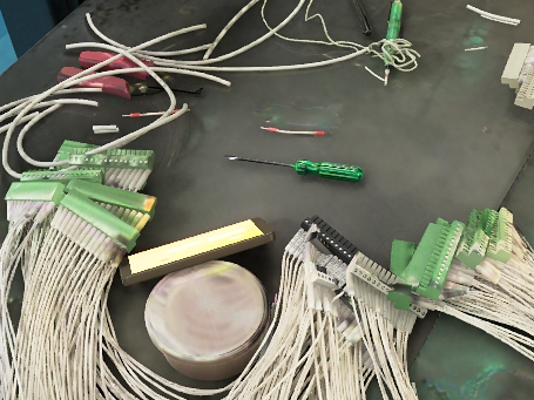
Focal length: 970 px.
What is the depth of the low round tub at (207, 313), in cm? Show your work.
Real span ≈ 10.3 cm
Opposite edges: (151, 340), (269, 303)
Span in pixels = √((269 - 151)² + (340 - 303)²) = 124 px
Distance from the camera = focal length × real span / span in pixels = 970 × 10.3 / 124 = 80.6 cm
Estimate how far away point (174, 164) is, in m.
1.01
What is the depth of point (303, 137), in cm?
102.1
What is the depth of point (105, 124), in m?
1.06
